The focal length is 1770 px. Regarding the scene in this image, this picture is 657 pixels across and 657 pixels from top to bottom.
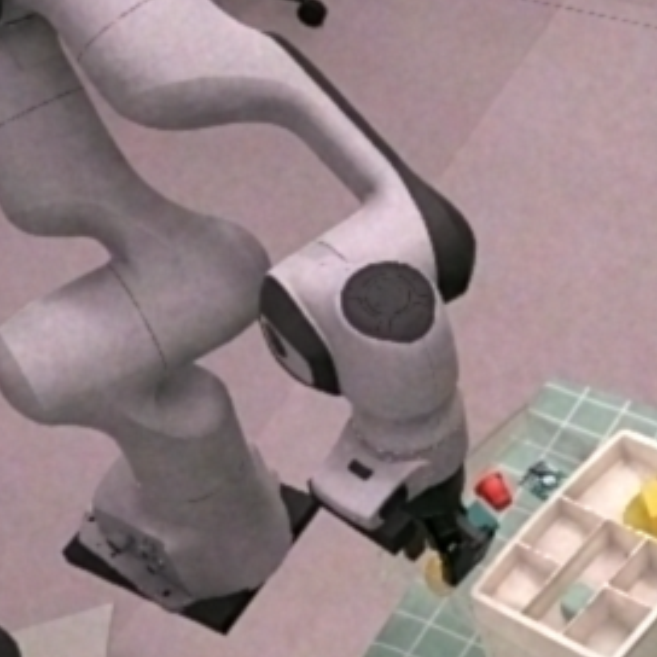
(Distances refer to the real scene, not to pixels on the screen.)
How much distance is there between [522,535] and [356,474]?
0.194 metres

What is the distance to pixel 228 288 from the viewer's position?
152.7cm

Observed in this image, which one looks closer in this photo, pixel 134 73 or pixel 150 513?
pixel 134 73

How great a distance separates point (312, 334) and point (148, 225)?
24.9cm

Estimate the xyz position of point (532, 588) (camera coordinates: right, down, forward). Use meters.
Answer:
(0.171, 0.218, 1.471)

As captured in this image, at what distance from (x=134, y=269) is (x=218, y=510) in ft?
0.924

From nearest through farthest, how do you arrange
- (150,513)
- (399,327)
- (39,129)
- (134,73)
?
1. (399,327)
2. (134,73)
3. (39,129)
4. (150,513)

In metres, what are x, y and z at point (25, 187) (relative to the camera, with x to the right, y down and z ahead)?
(-0.248, -0.116, 1.494)

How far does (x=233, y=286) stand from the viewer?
1.529 meters

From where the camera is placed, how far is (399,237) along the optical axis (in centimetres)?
136.2

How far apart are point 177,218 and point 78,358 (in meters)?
0.147

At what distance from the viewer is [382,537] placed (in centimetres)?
136.1

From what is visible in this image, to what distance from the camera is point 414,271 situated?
50.83 inches

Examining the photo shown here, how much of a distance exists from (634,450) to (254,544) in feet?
1.339

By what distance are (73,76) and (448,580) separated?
1.737ft

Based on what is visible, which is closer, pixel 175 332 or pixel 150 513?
pixel 175 332

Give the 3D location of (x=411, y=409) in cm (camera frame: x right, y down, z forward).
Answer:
(6.1, 6.0, 130.4)

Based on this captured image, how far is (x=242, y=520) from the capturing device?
1.707 m

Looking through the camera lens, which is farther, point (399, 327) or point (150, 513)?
point (150, 513)

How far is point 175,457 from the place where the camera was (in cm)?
161.3

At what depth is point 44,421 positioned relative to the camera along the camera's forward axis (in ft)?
4.988

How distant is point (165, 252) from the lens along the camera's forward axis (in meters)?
1.512

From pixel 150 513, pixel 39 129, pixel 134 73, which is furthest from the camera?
pixel 150 513
